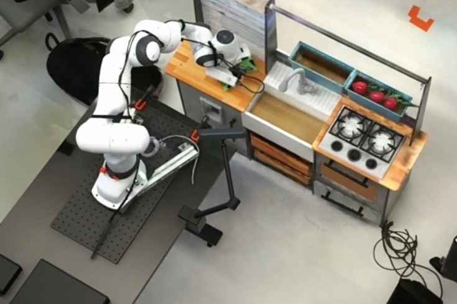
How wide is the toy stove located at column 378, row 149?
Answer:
0.30 m or so.
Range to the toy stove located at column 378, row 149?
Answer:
About 4.30 m.
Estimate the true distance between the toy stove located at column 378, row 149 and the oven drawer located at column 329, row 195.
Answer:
About 0.51 m apart.
